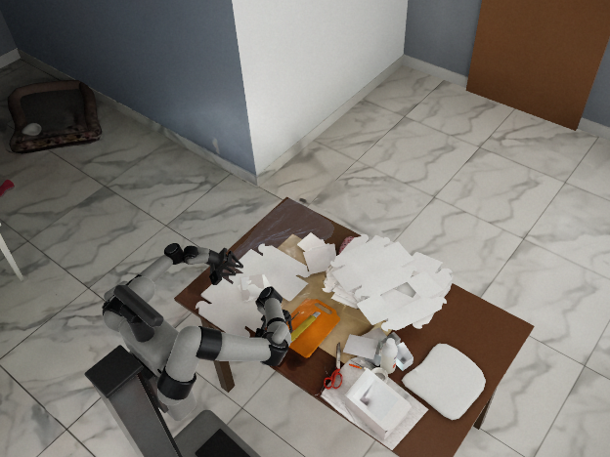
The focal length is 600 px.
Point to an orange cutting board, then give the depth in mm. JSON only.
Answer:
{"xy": [326, 325], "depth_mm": 2309}

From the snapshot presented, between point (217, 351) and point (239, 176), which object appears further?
point (239, 176)

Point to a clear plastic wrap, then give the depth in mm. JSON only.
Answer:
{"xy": [301, 221], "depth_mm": 2687}

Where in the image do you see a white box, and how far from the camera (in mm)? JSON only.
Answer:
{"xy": [382, 405], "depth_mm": 1981}

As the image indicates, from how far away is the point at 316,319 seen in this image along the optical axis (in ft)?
7.642

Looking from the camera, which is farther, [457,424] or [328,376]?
[328,376]

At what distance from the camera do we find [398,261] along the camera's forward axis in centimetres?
239.1

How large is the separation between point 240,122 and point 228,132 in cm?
19.0

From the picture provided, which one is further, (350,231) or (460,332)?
(350,231)

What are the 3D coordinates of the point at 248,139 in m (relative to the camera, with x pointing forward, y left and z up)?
(3.727, 0.347, 0.552)

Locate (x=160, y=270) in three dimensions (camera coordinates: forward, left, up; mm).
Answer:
(2214, 530, -156)

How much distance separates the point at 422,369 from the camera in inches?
84.64

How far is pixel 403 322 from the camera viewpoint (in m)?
2.171

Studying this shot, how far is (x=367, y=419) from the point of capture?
78.90 inches

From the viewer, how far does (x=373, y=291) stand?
7.515 feet

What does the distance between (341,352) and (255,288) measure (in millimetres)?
449

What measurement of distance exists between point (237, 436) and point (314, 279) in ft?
2.609

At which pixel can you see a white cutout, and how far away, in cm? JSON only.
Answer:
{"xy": [359, 261], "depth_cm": 241.2}

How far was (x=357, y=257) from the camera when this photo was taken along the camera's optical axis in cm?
242.8

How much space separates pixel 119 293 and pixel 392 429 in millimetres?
993

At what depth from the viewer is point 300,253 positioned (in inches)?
101.04
